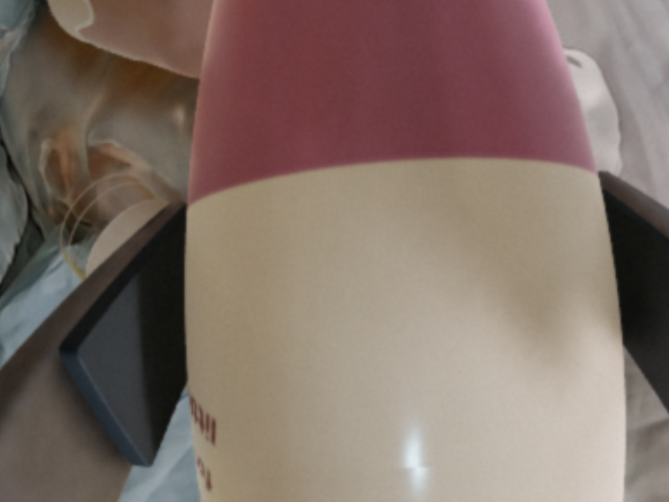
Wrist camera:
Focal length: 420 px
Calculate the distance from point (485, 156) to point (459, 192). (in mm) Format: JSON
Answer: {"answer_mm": 5}
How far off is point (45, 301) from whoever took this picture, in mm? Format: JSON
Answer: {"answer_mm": 298}
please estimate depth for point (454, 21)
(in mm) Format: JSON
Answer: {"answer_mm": 39}
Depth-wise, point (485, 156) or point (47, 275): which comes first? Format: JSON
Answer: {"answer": "point (485, 156)"}
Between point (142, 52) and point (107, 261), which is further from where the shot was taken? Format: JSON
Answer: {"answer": "point (142, 52)"}
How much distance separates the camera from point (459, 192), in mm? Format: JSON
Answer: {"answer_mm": 37}
